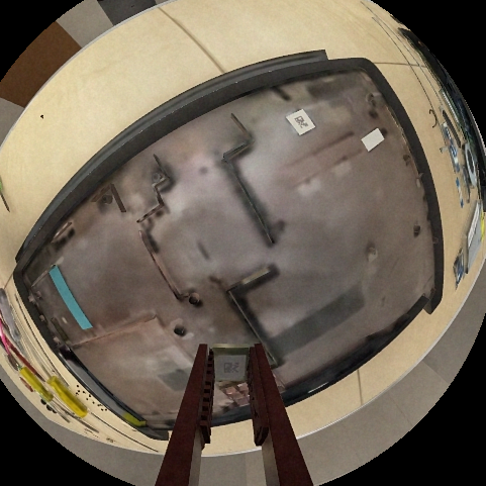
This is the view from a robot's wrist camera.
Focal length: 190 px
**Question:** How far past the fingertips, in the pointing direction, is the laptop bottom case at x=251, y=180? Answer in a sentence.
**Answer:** To be level with the laptop bottom case at x=251, y=180, the gripper must still advance 1.0 in.

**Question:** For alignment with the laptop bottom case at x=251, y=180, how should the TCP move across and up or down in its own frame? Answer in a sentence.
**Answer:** Aligning the claw with the laptop bottom case at x=251, y=180 in the gripper's frame takes 0.4 in to the right and 3.4 in up.

